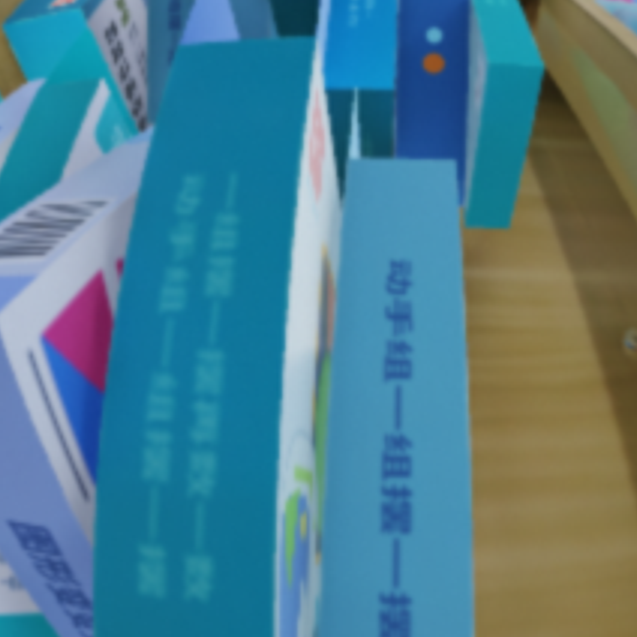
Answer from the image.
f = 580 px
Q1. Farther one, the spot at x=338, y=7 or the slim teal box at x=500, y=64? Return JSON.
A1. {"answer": "spot at x=338, y=7"}

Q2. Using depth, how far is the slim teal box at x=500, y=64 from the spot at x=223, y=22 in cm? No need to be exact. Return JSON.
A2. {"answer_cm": 10}

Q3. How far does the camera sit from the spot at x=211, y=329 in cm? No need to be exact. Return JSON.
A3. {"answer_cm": 8}

